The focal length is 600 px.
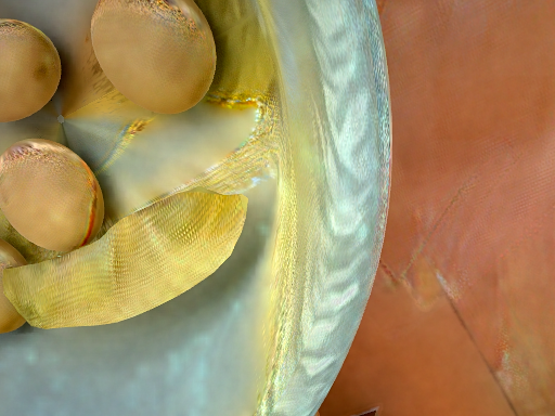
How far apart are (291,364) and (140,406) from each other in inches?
4.54

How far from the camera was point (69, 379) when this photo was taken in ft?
0.978

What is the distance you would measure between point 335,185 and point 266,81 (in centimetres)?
11.9

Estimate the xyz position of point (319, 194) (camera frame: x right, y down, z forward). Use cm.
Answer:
(1.2, -0.4, 17.0)

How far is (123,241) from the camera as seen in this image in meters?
0.255

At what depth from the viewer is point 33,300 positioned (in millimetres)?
288

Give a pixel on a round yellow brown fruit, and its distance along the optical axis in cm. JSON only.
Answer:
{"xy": [68, 203], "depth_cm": 27.2}

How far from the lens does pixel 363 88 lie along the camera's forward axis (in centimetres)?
14.5

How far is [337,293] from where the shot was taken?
0.158 meters

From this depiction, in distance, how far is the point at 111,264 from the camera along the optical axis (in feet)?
0.855

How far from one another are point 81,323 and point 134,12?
0.140 m

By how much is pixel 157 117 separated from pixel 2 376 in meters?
0.155

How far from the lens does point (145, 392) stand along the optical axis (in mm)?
264

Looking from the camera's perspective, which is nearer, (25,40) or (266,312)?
(266,312)

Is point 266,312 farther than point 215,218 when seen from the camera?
No

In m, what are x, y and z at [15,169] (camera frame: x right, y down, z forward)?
(-0.120, -0.018, 0.272)

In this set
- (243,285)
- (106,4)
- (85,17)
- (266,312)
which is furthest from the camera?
(85,17)

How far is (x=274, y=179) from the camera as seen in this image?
26.6cm
